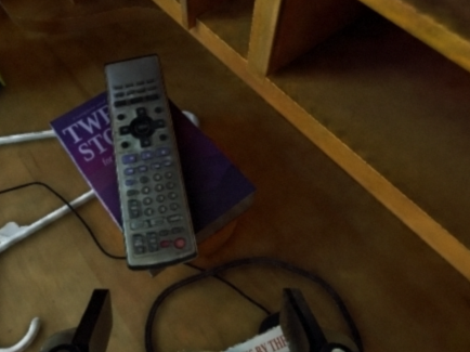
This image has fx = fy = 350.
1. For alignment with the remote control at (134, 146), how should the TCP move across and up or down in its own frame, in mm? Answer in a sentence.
The in-plane displacement between the gripper axis and the remote control amounts to 48 millimetres left and 41 millimetres up.
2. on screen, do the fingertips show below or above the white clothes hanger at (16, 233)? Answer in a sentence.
In the photo, the fingertips are below the white clothes hanger at (16, 233).
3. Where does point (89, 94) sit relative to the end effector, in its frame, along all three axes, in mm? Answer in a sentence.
For the jaws to reach point (89, 94), they need to travel 128 millimetres left, 66 millimetres up and 309 millimetres forward.
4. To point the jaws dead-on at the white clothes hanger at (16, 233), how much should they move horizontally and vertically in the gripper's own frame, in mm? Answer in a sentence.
In the tool frame, pointing the fingers straight at the white clothes hanger at (16, 233) calls for a shift of 177 millimetres left and 55 millimetres down.
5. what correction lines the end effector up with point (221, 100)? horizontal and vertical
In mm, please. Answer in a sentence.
Along its own axes, the gripper should go toward point (221, 100) by 35 millimetres right and 61 millimetres up.
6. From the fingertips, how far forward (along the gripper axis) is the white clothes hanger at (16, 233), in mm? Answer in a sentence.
Along where the gripper points, the separation between its tips and the white clothes hanger at (16, 233) is 170 millimetres.
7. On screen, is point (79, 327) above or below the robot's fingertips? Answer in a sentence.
In the photo, point (79, 327) is below the robot's fingertips.
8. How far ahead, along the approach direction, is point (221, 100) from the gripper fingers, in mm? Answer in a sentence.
To be level with point (221, 100), the gripper must still advance 292 millimetres.
